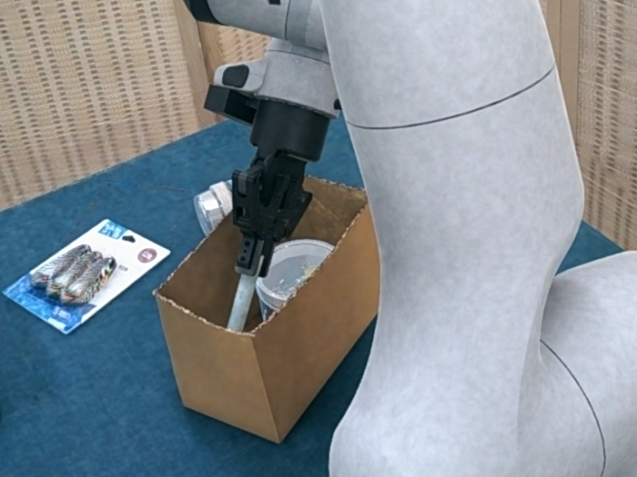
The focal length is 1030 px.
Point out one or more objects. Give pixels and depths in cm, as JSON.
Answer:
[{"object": "white marker", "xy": [239, 318], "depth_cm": 103.5}]

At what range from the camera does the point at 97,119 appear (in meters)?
1.84

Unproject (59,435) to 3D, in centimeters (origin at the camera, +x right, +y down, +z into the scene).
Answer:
(-26.5, 20.2, 106.7)

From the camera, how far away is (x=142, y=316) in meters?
1.19

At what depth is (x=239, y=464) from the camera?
1.01 meters

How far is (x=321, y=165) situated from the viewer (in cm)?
138.7

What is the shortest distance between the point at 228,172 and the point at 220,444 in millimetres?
466

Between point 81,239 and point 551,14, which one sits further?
point 551,14

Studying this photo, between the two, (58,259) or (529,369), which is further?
(58,259)

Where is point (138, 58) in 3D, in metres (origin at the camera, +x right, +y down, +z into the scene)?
(-0.311, -0.312, 1.775)

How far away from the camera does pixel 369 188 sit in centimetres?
52.5

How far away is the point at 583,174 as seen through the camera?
70.28 inches

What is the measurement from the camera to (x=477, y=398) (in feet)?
1.68

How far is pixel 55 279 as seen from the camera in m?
1.23

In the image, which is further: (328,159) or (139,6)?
(139,6)

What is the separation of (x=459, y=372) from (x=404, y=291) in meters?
0.05

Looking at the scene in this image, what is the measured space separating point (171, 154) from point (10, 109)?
49.8 cm

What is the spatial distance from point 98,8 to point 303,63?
0.82 m
